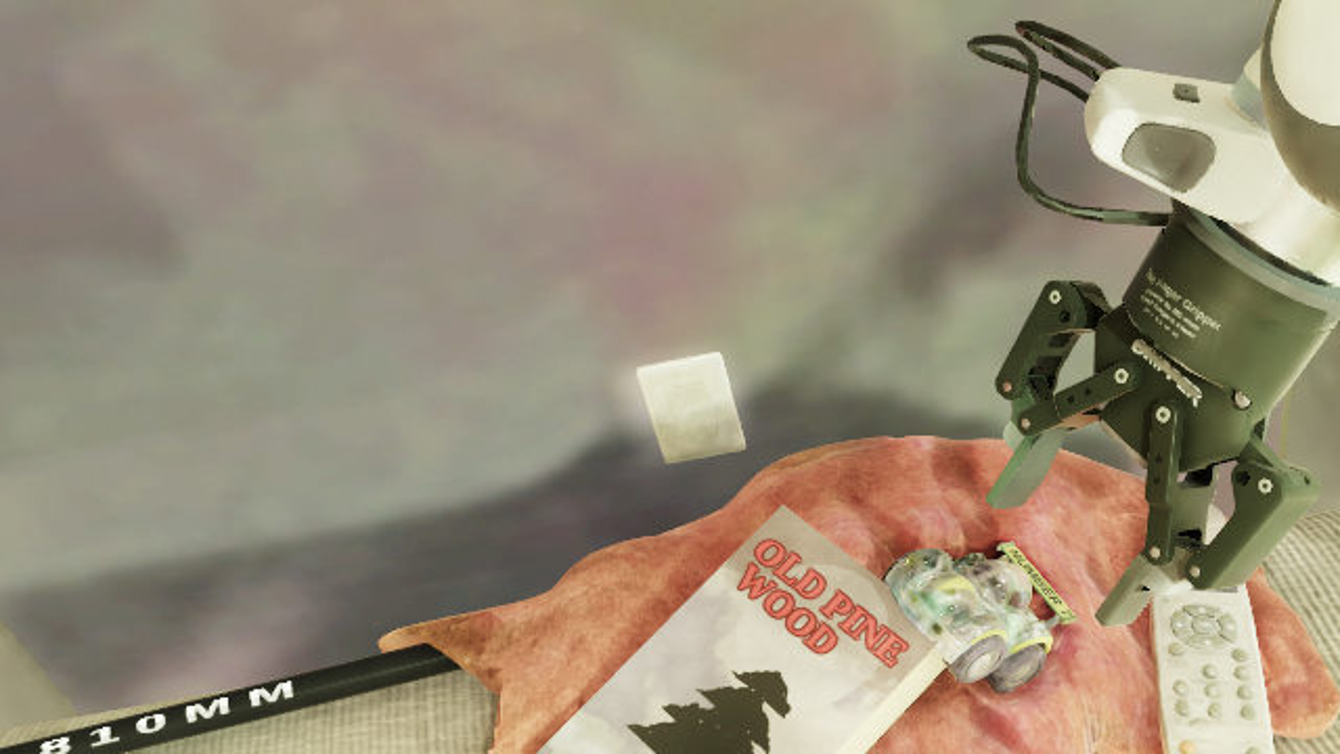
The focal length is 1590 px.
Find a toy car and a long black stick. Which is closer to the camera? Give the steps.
Toy car: at (989, 600), depth ≈ 70.7 cm
Long black stick: at (359, 671), depth ≈ 83.0 cm
Depths: 70.7 < 83.0
Answer: toy car
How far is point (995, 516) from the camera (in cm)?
78.9
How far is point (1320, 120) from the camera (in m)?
0.455
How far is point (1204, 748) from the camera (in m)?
0.700
